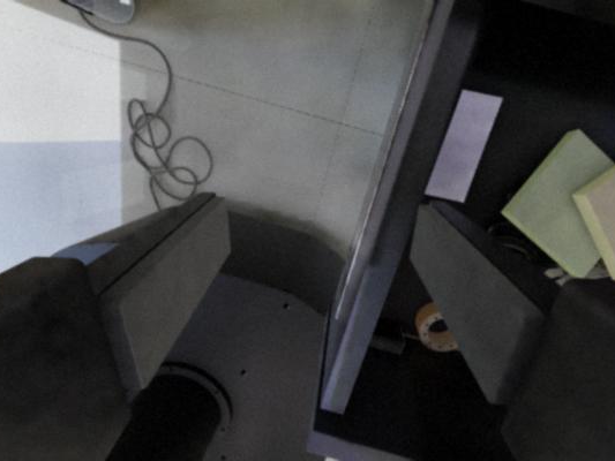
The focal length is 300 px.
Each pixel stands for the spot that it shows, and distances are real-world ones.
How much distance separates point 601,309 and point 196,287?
0.066m

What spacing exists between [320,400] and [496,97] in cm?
24.0

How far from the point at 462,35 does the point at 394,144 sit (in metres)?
0.063

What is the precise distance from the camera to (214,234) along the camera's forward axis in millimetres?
76

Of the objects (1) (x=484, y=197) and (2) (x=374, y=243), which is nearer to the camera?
(2) (x=374, y=243)

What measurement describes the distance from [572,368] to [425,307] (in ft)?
0.821

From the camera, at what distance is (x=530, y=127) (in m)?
0.215

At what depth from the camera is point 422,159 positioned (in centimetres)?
13.6

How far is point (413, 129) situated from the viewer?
0.133 metres

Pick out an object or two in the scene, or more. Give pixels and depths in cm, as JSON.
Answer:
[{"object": "scissors", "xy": [527, 252], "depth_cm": 22.7}, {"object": "pale green notepad", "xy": [544, 194], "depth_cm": 20.6}]

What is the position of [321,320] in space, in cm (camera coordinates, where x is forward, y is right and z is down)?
(47.6, 2.3, 14.5)

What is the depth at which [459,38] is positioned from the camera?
12.0 centimetres

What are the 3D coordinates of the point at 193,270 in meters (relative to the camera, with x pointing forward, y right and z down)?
(0.064, -0.024, 0.008)

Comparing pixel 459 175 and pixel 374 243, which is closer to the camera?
pixel 374 243

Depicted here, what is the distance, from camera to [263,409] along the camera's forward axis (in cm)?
55.2

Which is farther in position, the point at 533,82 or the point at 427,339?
the point at 427,339

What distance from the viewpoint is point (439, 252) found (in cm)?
6.8

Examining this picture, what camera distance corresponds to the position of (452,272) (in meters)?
0.060
